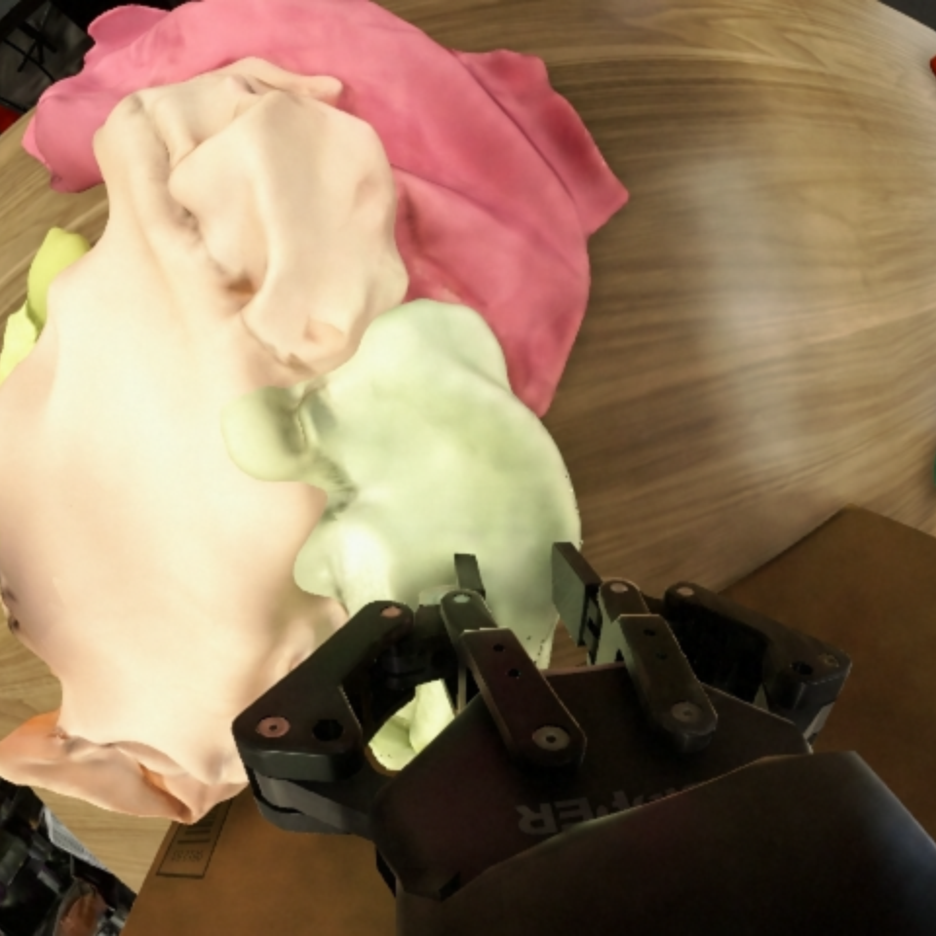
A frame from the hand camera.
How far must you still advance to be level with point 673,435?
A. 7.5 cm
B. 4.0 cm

B.

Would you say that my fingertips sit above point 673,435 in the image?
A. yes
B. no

B.

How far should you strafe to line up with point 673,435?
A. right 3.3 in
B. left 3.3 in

A.

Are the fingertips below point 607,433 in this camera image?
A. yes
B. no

A.

